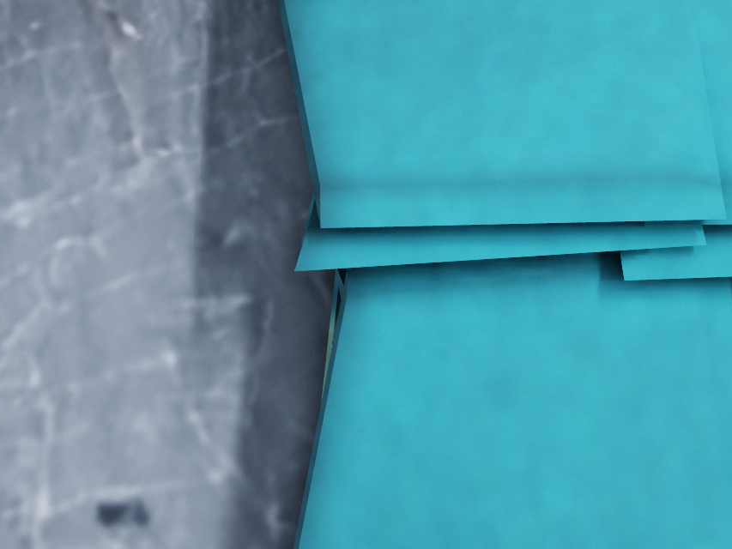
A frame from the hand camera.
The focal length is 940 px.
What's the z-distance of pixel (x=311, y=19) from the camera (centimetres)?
15.0 centimeters
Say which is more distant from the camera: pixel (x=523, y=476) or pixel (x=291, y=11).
pixel (x=291, y=11)
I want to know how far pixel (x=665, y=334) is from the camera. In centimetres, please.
12.7 centimeters
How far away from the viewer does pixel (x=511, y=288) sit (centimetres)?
13.2 centimeters
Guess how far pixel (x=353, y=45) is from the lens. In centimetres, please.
14.5 centimeters
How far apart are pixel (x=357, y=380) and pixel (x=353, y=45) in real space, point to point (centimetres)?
5.2 centimeters
